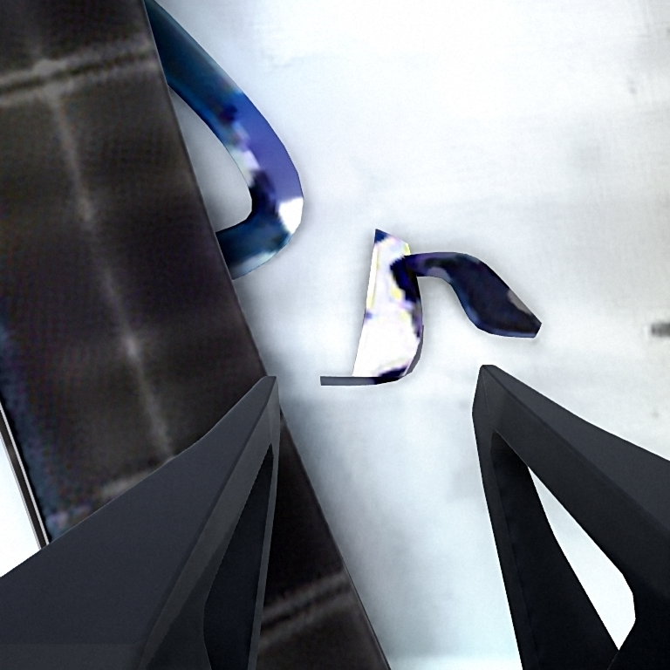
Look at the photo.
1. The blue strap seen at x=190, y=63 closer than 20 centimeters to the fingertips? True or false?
True
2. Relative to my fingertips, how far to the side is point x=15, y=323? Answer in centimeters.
Left: 9.1 centimeters
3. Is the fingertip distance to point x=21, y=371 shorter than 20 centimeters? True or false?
True
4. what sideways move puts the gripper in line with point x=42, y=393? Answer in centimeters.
Left: 8.4 centimeters
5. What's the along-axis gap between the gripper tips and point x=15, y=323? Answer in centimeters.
2.4 centimeters
